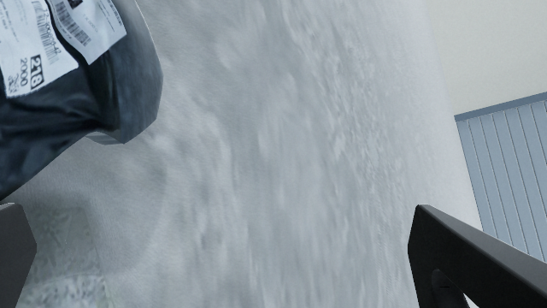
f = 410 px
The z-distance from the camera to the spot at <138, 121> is 61.9 cm.
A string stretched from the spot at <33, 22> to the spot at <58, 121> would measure 11.6 cm.
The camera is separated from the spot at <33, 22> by 47.3 cm.
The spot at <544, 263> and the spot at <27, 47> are 54.0 cm apart.
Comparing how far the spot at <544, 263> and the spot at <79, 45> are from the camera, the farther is the spot at <79, 45>.
